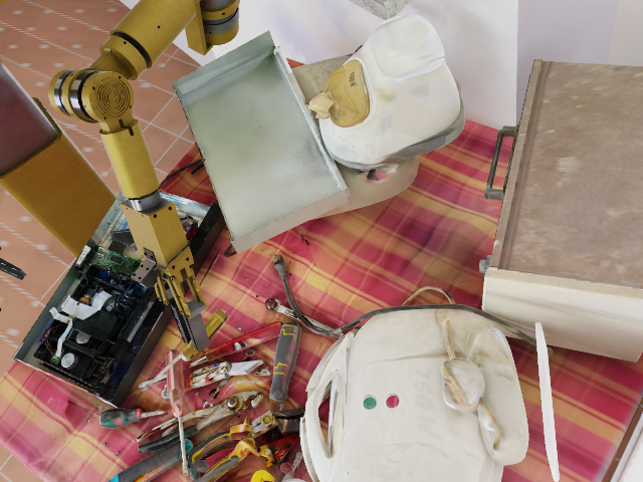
Question: need distance the grey metal cover at (254, 106) to the red screwdriver at (242, 343)
A. 41.0 centimetres
B. 87.0 centimetres
C. 19.3 centimetres
D. 9.1 centimetres
Answer: A.

Question: What's the actual width of the grey metal cover at (254, 106)?
A. 20.0 centimetres
B. 13.8 centimetres
Answer: A.

Question: How far off is the black disc drive at (105, 328) from whoever took this picture?
A. 437.0 centimetres
B. 280.0 centimetres
C. 115.0 centimetres
D. 179.4 centimetres
Answer: C.

